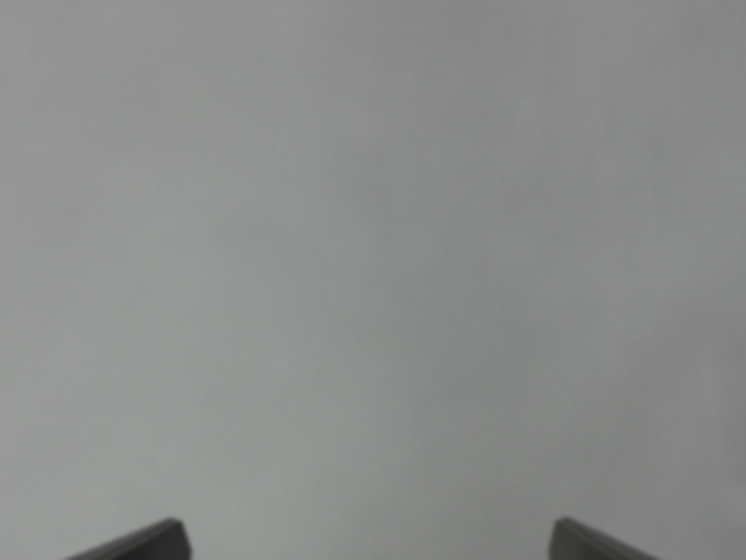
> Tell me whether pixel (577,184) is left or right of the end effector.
Right, as far as I can tell.
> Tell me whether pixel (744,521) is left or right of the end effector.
Right, as far as I can tell.
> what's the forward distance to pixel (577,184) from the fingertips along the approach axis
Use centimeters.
36.3 centimeters in the pointing direction.
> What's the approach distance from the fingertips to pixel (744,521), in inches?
About 7.2 inches, forward only.
